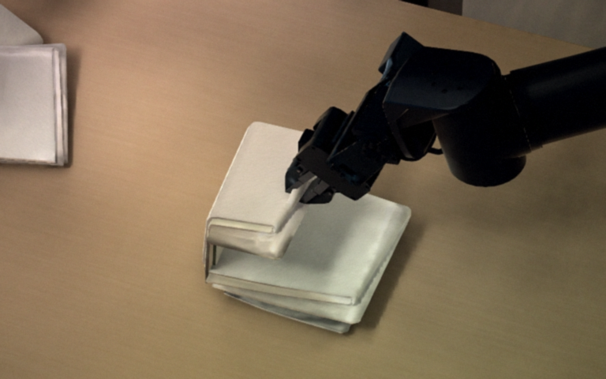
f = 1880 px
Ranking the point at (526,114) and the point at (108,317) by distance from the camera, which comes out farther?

The point at (108,317).

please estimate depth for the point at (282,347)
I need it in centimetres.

204cm.

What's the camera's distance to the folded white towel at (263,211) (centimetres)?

200cm.

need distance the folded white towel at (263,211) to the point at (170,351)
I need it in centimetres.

19cm.

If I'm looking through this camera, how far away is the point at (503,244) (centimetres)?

211cm.

